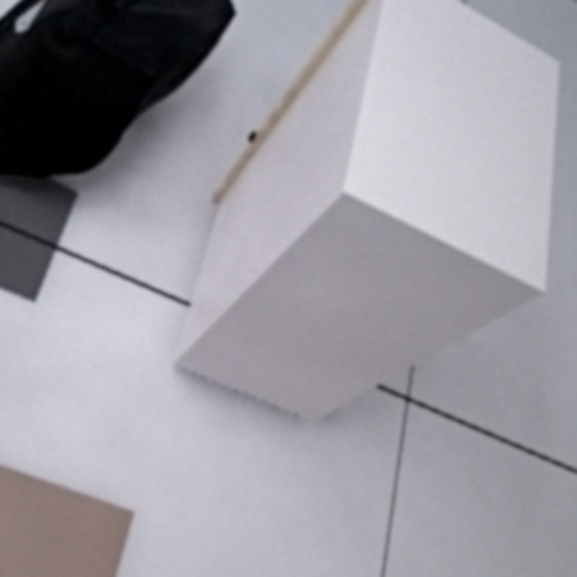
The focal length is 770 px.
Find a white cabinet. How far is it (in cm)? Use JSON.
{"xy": [418, 151], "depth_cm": 143.5}
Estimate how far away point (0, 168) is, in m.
2.066
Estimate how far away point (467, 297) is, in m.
1.519
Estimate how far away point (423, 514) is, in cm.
230.6
